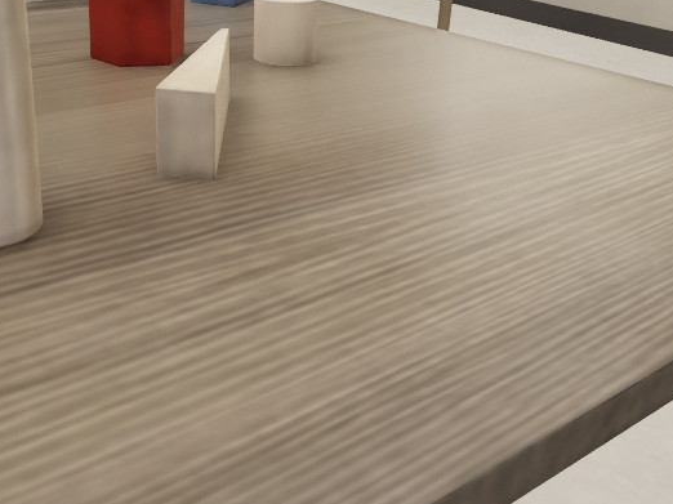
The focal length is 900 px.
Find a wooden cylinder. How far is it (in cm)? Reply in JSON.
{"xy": [294, 26], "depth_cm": 41.1}
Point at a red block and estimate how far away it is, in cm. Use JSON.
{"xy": [123, 35], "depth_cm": 39.9}
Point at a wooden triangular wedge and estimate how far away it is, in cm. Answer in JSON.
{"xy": [197, 139], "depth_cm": 28.0}
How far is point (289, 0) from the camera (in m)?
0.408
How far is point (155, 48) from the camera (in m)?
0.406
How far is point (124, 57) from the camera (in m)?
0.403
